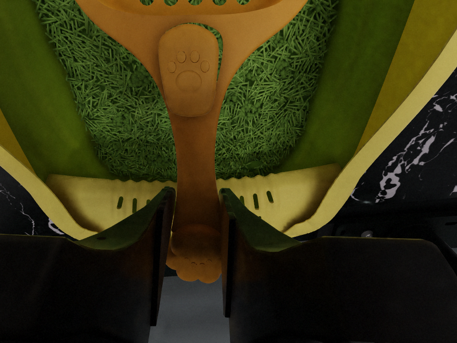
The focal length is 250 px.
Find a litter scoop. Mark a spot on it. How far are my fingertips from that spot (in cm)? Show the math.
Where the fingertips would meet: pixel (199, 184), depth ~ 14.2 cm
Litter scoop: pixel (178, 58), depth ~ 7.8 cm
Ahead = object depth - fingertip depth = 7.8 - 14.2 = -6.4 cm
Right of the fingertips ~ -0.6 cm
Down from the fingertips ~ -4.3 cm
Distance = sqrt(ahead**2 + right**2 + down**2) = sqrt((-6.4)**2 + (-0.6)**2 + (-4.3)**2) = 7.7 cm
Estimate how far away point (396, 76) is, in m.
0.152
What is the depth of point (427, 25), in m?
0.129
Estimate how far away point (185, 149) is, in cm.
11.1
